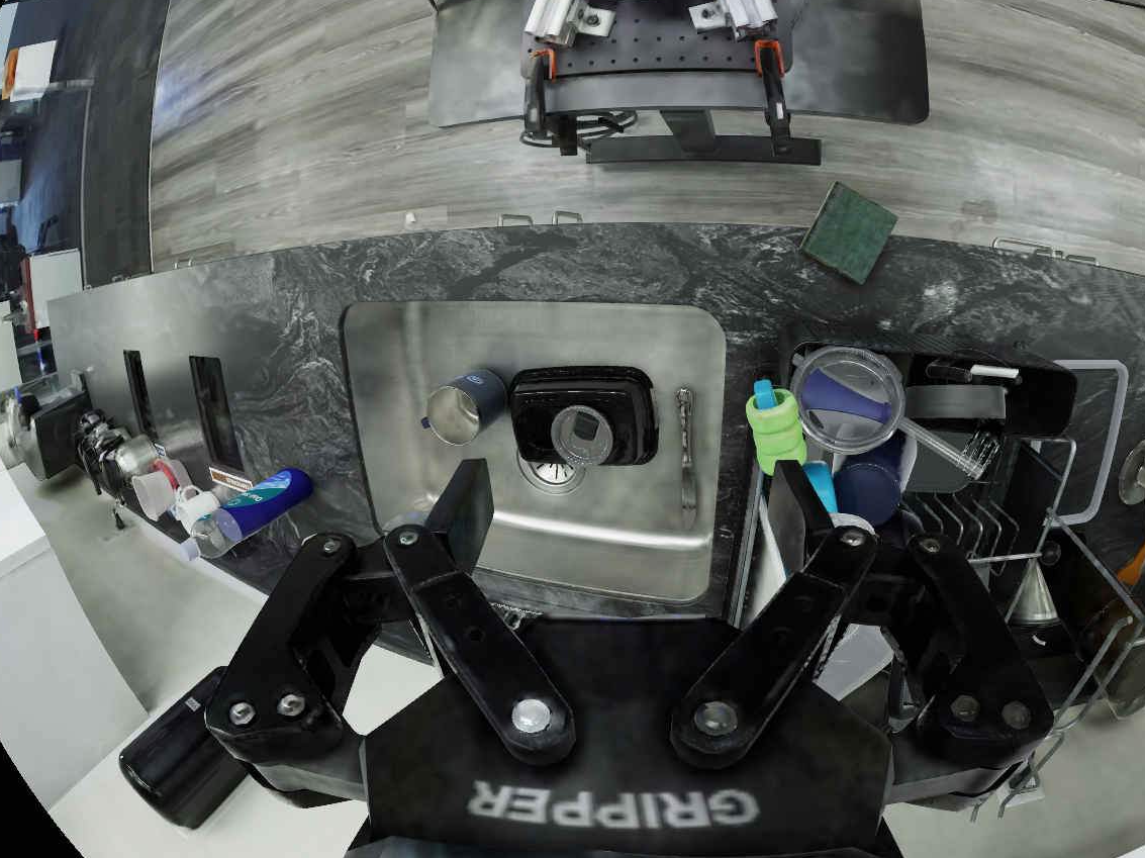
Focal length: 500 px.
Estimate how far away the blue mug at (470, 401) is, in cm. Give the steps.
Physical span: about 12.6 cm
Endpoints: (433, 431), (499, 379)
Span in the image = sqrt((499 - 433)^2 + (431 - 379)^2) = 84 px
Distance from the camera = focal length * physical span / span in the image = 500 * 12.6 / 84 = 75.0 cm
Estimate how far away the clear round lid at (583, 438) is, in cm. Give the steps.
Physical span: about 8.8 cm
Endpoints: (568, 407), (597, 465)
Span in the image = sqrt((597 - 568)^2 + (465 - 407)^2) = 65 px
Distance from the camera = focal length * physical span / span in the image = 500 * 8.8 / 65 = 67.7 cm
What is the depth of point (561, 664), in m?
0.074
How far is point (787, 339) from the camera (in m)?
0.404
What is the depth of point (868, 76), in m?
0.439
